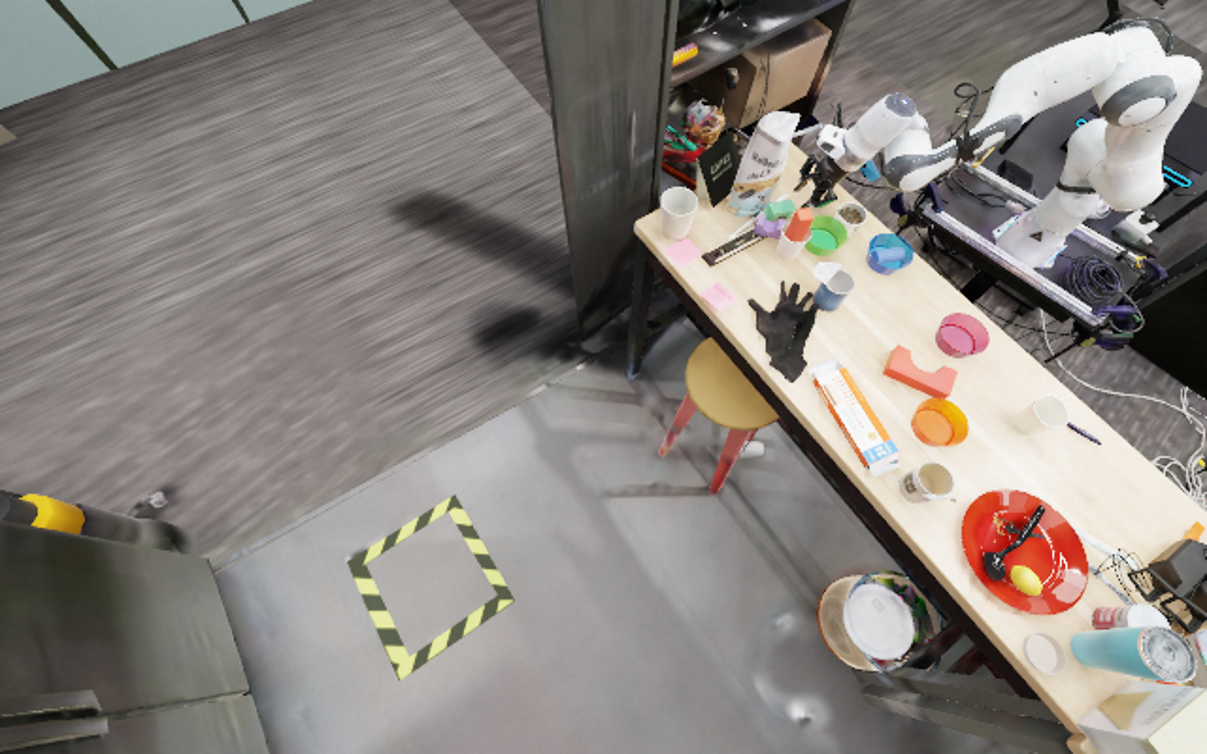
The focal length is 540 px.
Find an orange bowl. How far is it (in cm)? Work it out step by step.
Pixel: (943, 419)
Edge pixels: (911, 422), (967, 422)
Size in pixels = 967 - 911 = 56 px
True size ≈ 13.4 cm
Distance = focal length · true size / size in pixels = 540 · 13.4 / 56 = 129.2 cm
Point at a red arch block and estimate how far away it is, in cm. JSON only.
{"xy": [902, 366], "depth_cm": 132.9}
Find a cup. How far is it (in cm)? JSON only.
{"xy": [1047, 409], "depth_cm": 126.9}
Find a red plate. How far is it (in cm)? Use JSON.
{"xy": [987, 513], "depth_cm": 120.8}
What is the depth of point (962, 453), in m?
1.274
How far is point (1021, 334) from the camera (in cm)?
251.0
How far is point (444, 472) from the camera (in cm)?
229.7
